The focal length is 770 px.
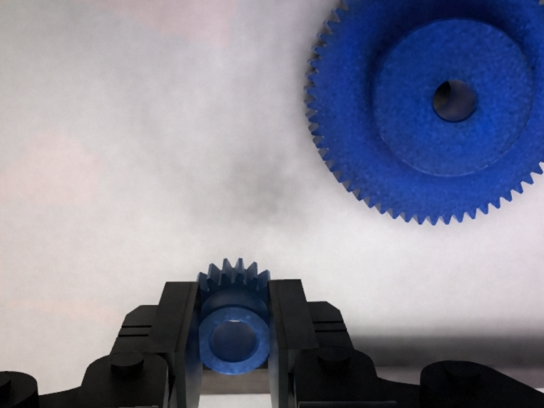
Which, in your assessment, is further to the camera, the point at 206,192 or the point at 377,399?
the point at 206,192

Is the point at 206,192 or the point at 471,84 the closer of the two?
the point at 471,84

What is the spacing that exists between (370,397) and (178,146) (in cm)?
9.8

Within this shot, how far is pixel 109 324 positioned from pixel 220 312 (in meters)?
0.055

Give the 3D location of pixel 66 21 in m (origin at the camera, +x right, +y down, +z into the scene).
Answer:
(-0.048, -0.042, 0.179)

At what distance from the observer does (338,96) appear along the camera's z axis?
0.573 ft

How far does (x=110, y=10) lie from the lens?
179 mm

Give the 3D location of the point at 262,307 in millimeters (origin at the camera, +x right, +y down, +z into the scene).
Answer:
(-2, 21, 158)

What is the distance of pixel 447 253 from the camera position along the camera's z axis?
0.194 m

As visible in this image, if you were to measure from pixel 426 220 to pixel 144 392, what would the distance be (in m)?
0.105

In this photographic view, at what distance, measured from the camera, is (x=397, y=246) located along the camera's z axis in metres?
0.194

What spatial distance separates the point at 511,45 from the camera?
0.163 m

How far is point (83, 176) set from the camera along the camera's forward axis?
187mm

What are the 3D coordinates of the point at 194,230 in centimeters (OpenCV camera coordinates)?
(-1.9, 0.7, 19.1)

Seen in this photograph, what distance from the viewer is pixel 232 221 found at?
19.1 cm

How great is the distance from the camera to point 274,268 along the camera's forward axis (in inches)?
7.63

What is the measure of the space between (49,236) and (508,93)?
0.114m

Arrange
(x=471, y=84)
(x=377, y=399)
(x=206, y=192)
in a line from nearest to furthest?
(x=377, y=399), (x=471, y=84), (x=206, y=192)

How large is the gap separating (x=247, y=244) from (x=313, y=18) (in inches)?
2.25

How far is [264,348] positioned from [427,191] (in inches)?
2.22

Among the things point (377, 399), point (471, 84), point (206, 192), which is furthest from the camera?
point (206, 192)

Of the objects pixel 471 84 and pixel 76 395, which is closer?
pixel 76 395

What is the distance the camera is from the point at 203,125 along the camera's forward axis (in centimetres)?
18.5
